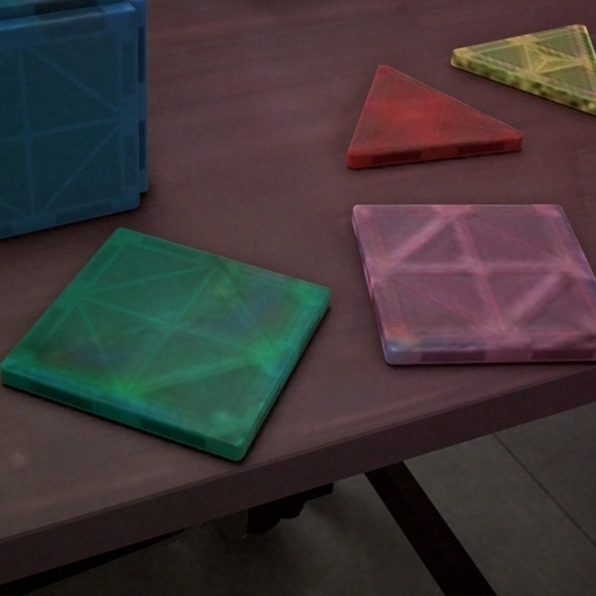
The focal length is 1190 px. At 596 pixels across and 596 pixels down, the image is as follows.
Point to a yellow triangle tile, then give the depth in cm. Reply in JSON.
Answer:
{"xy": [570, 50], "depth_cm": 50.9}

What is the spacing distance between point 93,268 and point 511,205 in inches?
5.80

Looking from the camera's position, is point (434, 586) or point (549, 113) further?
point (434, 586)

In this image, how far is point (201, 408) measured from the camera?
0.328 metres

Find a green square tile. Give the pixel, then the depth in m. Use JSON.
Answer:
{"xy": [146, 311], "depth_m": 0.357}

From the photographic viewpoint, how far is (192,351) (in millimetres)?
346

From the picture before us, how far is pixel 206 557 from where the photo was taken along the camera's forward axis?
121.0 centimetres

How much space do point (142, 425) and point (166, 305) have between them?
47mm

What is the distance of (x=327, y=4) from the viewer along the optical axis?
21.29 inches

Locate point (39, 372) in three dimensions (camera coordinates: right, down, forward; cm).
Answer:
(-7.3, 2.1, 33.4)

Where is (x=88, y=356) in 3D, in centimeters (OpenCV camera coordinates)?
(-6.0, 1.7, 34.0)

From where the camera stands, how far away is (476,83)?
49.5 centimetres

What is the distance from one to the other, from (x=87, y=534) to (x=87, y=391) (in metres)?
0.041

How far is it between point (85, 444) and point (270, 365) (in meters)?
0.058

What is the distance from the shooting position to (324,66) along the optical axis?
49.6 cm

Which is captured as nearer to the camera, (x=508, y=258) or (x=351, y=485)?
(x=508, y=258)

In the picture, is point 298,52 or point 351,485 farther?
point 351,485

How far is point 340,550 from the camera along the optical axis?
123.0cm

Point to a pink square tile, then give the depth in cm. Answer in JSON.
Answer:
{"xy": [503, 279], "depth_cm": 38.3}

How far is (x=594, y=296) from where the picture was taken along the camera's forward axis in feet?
1.246

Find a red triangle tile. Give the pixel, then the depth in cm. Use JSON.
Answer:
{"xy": [411, 127], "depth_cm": 45.1}
